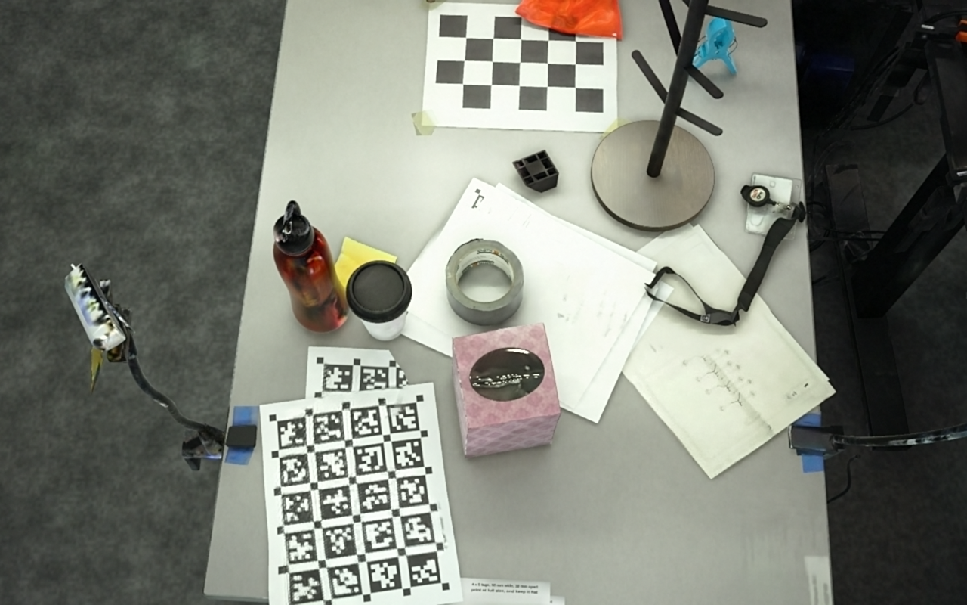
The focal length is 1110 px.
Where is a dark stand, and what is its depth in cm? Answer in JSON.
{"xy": [632, 159], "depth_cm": 154.6}
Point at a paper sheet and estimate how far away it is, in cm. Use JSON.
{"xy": [599, 391], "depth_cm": 142.5}
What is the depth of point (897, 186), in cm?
239.2
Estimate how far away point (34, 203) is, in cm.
237.0
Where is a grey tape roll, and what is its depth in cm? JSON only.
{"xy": [508, 260], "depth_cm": 144.3}
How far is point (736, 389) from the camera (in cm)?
142.9
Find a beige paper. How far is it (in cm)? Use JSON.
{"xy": [764, 394], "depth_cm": 142.6}
